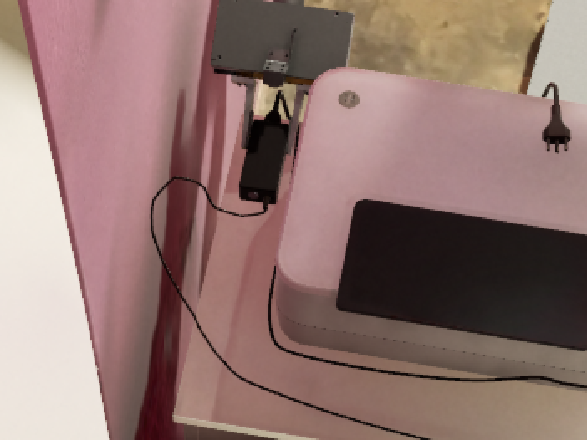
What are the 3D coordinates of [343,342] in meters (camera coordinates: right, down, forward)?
(0.054, 0.132, 1.712)

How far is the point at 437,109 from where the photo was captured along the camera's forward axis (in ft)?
5.70

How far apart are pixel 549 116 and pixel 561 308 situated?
9.49 inches

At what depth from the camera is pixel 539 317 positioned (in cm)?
160.2

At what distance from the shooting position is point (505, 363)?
1.69 metres

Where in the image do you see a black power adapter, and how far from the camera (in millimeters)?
(270,146), 1837 millimeters

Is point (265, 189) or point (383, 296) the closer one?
point (383, 296)

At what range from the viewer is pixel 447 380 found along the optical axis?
1723 mm

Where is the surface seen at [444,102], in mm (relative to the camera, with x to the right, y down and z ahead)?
(165, -129, 1743)

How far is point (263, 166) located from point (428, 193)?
0.23 m

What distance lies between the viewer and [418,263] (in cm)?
163.3

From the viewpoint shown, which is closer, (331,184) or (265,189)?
(331,184)

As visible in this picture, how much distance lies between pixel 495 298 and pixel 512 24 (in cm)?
138.6

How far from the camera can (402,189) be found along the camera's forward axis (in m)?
1.68

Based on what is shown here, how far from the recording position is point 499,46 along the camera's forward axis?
2.89 meters

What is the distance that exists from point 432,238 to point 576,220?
0.16 m

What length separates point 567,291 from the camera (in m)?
1.62
